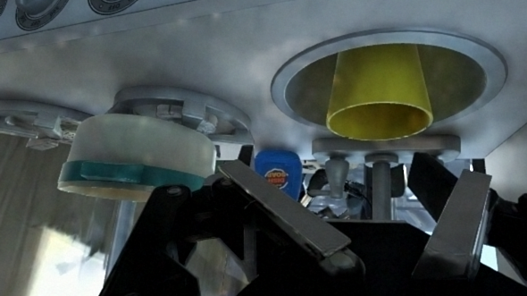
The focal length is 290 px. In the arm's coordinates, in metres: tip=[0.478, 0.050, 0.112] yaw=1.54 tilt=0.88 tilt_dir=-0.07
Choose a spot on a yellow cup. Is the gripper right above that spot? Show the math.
Yellow cup: at (373, 79)
Going straight down, the gripper lands at: (334, 18)
Error right in the picture ≈ 0.029 m
Error up in the picture ≈ -0.009 m
Picture right, in the arm's axes = (cos(yaw), sin(yaw)) = (cos(1.54), sin(1.54)) = (0.031, 1.000)
Picture up, in the arm's axes = (-sin(yaw), cos(yaw)) = (-1.000, 0.031)
Move = error right * picture right + error up * picture up = 0.029 * (0.031, 1.000) + (-0.009) * (-1.000, 0.031) = (0.010, 0.029) m
Goal = tip + move = (0.478, 0.050) + (0.010, 0.029) = (0.488, 0.079) m
Distance to move = sqrt(0.010^2 + 0.029^2) = 0.031 m
Lined up (within 0.02 m)? 0.031 >= 0.02, so no
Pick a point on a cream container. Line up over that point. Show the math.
Cream container: at (168, 151)
Going straight down, the gripper lands at: (334, 18)
Error right in the picture ≈ -0.116 m
Error up in the picture ≈ -0.056 m
Picture right, in the arm's axes = (cos(yaw), sin(yaw)) = (cos(1.54), sin(1.54)) = (0.031, 1.000)
Picture up, in the arm's axes = (-sin(yaw), cos(yaw)) = (-1.000, 0.031)
Move = error right * picture right + error up * picture up = -0.116 * (0.031, 1.000) + (-0.056) * (-1.000, 0.031) = (0.052, -0.118) m
Goal = tip + move = (0.478, 0.050) + (0.052, -0.118) = (0.530, -0.068) m
Distance to move = sqrt(0.052^2 + (-0.118)^2) = 0.129 m
Lined up before the move (within 0.02 m)? 0.129 >= 0.02, so no
